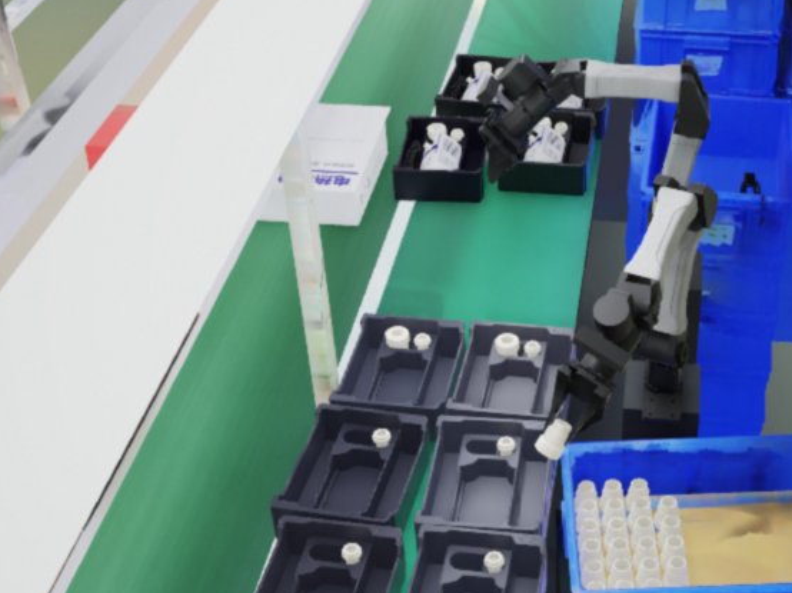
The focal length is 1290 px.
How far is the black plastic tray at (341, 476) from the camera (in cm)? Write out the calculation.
Physical size ≈ 21.5 cm
Endpoints: (291, 470), (420, 486)
Apparent size = √((420 - 291)² + (486 - 470)²) = 130 px
Distance from the camera = focal length · physical size / apparent size = 1290 · 21.5 / 130 = 213.3 cm
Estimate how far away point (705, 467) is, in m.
2.300
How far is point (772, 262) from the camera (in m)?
2.913
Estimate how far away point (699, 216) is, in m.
2.210
